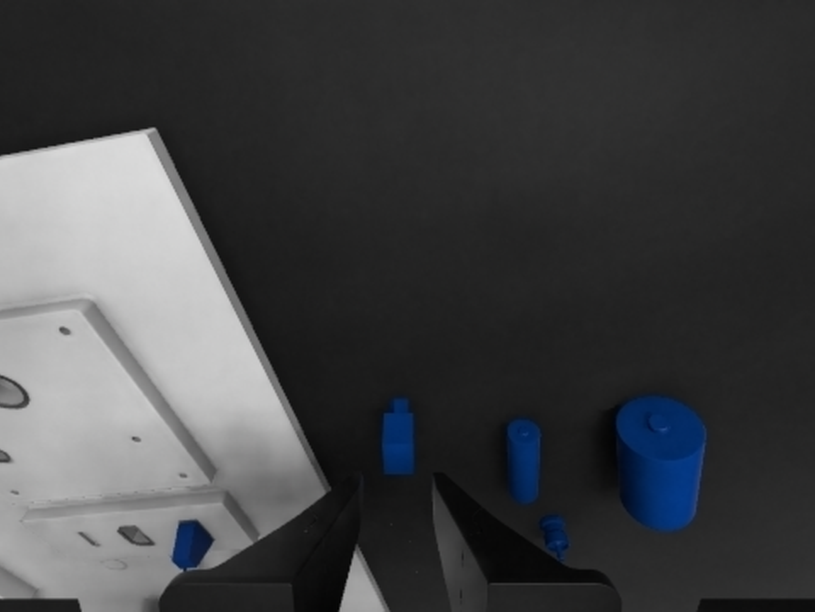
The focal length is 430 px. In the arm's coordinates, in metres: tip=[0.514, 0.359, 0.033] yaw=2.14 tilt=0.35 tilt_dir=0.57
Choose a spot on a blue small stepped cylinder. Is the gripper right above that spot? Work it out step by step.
Blue small stepped cylinder: pixel (556, 544)
Going straight down, the gripper lands at: (398, 449)
Offset right in the picture ~ 0.090 m
Offset up in the picture ~ -0.106 m
Picture right, in the arm's axes = (cos(yaw), sin(yaw)) = (cos(2.14), sin(2.14)) = (-0.539, 0.842)
Picture up, in the arm's axes = (-sin(yaw), cos(yaw)) = (-0.842, -0.539)
Move = offset right * picture right + offset up * picture up = 0.090 * (-0.539, 0.842) + (-0.106) * (-0.842, -0.539) = (0.041, 0.133) m
New position = tip + move = (0.514, 0.359) + (0.041, 0.133) = (0.555, 0.492) m
Distance to move = sqrt(0.041**2 + 0.133**2) = 0.139 m
Lined up (within 0.02 m)? 0.139 >= 0.02, so no
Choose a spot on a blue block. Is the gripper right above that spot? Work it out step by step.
Blue block: pixel (192, 546)
Going straight down, the gripper lands at: (398, 449)
Offset right in the picture ~ -0.108 m
Offset up in the picture ~ -0.084 m
Picture right, in the arm's axes = (cos(yaw), sin(yaw)) = (cos(2.14), sin(2.14)) = (-0.539, 0.842)
Picture up, in the arm's axes = (-sin(yaw), cos(yaw)) = (-0.842, -0.539)
Move = offset right * picture right + offset up * picture up = -0.108 * (-0.539, 0.842) + (-0.084) * (-0.842, -0.539) = (0.129, -0.046) m
New position = tip + move = (0.514, 0.359) + (0.129, -0.046) = (0.643, 0.313) m
Distance to move = sqrt(0.129**2 + (-0.046)**2) = 0.137 m
Lined up (within 0.02 m)? 0.137 >= 0.02, so no
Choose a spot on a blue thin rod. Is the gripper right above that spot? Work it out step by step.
Blue thin rod: pixel (517, 430)
Going straight down, the gripper lands at: (398, 449)
Offset right in the picture ~ 0.055 m
Offset up in the picture ~ -0.014 m (measured in the arm's xy plane; from this camera angle, the point appears above the landing spot)
Picture right, in the arm's axes = (cos(yaw), sin(yaw)) = (cos(2.14), sin(2.14)) = (-0.539, 0.842)
Picture up, in the arm's axes = (-sin(yaw), cos(yaw)) = (-0.842, -0.539)
Move = offset right * picture right + offset up * picture up = 0.055 * (-0.539, 0.842) + (-0.014) * (-0.842, -0.539) = (-0.018, 0.054) m
New position = tip + move = (0.514, 0.359) + (-0.018, 0.054) = (0.496, 0.413) m
Distance to move = sqrt((-0.018)**2 + 0.054**2) = 0.057 m
Lined up (within 0.02 m)? 0.057 >= 0.02, so no
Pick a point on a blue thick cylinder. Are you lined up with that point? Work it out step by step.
Blue thick cylinder: pixel (663, 463)
Going straight down, the gripper lands at: (398, 449)
Offset right in the picture ~ 0.105 m
Offset up in the picture ~ -0.001 m
Picture right, in the arm's axes = (cos(yaw), sin(yaw)) = (cos(2.14), sin(2.14)) = (-0.539, 0.842)
Picture up, in the arm's axes = (-sin(yaw), cos(yaw)) = (-0.842, -0.539)
Move = offset right * picture right + offset up * picture up = 0.105 * (-0.539, 0.842) + (-0.001) * (-0.842, -0.539) = (-0.056, 0.089) m
New position = tip + move = (0.514, 0.359) + (-0.056, 0.089) = (0.458, 0.448) m
Distance to move = sqrt((-0.056)**2 + 0.089**2) = 0.105 m
Lined up (within 0.02 m)? 0.105 >= 0.02, so no
